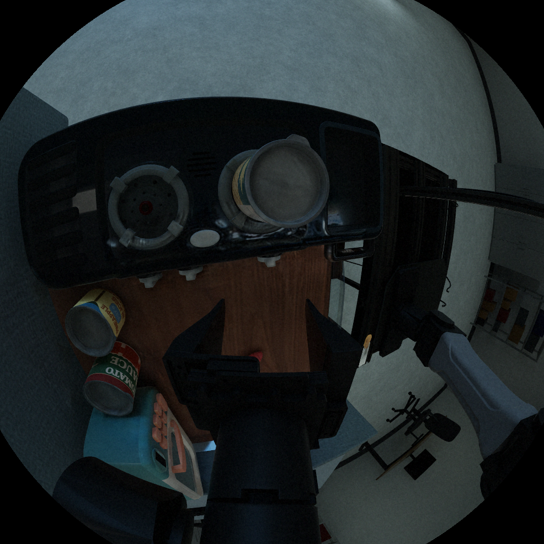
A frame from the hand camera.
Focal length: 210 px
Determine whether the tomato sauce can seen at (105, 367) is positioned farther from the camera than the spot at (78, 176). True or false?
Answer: True
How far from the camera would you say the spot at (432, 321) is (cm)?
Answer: 27.8 cm
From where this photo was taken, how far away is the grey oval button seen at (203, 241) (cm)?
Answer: 19.5 cm
